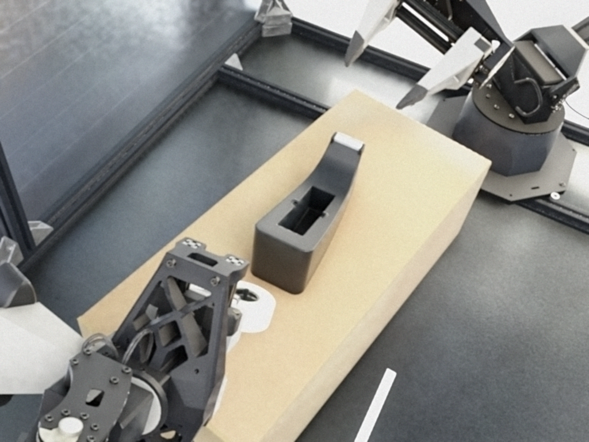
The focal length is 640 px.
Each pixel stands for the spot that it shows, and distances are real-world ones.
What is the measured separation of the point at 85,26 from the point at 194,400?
481 mm

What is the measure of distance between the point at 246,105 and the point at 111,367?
0.64 metres

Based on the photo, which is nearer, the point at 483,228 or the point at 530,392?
the point at 530,392

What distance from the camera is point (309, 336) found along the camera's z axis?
549mm

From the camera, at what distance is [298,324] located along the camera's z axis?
0.56 m

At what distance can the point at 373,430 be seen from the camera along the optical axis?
0.64 m

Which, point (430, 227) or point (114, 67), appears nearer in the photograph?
point (430, 227)

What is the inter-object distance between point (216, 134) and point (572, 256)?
1.612 feet

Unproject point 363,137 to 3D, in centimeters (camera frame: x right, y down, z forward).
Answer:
(7.7, -9.3, 71.7)

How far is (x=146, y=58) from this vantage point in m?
0.83

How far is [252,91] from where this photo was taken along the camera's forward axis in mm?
941

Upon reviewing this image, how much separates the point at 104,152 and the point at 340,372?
43.0 cm

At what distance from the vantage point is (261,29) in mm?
1029

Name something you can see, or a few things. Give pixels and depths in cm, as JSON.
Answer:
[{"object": "black tape dispenser", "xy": [306, 227], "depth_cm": 62.2}]

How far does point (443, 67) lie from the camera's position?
1.903 ft

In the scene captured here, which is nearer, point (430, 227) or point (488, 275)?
point (430, 227)

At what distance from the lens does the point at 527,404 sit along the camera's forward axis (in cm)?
67.0

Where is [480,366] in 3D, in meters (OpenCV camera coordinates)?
(0.201, 0.158, 0.693)
